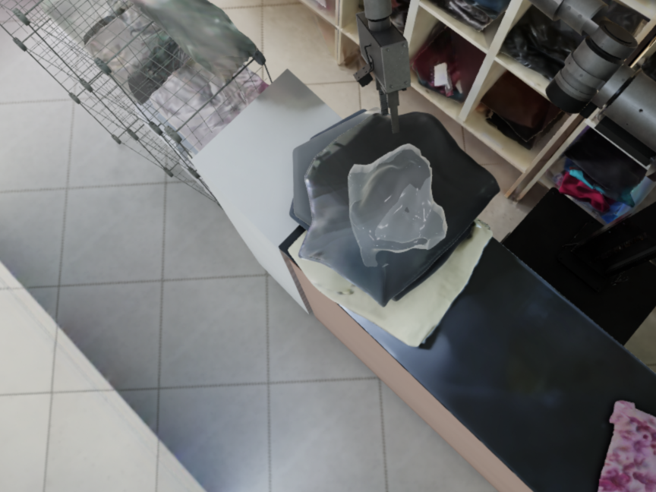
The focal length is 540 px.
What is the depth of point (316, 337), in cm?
211.7
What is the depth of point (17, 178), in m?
2.34
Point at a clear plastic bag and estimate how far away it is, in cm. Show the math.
Position in the image: (375, 209)
Edges: (379, 158), (408, 250)
Size in the image = sqrt((408 - 379)**2 + (250 - 158)**2) = 96 px
Actual size ~ 18.9 cm
Depth = focal length * actual size / size in the image = 540 * 18.9 / 96 = 106.3 cm
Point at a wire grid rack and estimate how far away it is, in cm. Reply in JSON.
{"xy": [23, 19], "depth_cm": 143.6}
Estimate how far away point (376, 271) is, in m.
1.02
